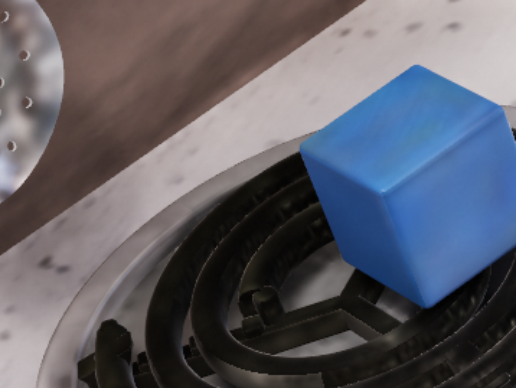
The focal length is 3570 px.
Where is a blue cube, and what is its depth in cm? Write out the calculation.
Position in the image: (388, 172)
Endpoints: (364, 99), (482, 269)
Size in the image = √((482 − 364)² + (269 − 99)²) = 207 px
True size ≈ 4.0 cm
Distance from the camera = focal length × true size ÷ size in the image = 3570 × 4.0 ÷ 207 = 69.0 cm
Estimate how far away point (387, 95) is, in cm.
68.9
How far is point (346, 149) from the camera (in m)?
0.68
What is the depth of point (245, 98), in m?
0.80
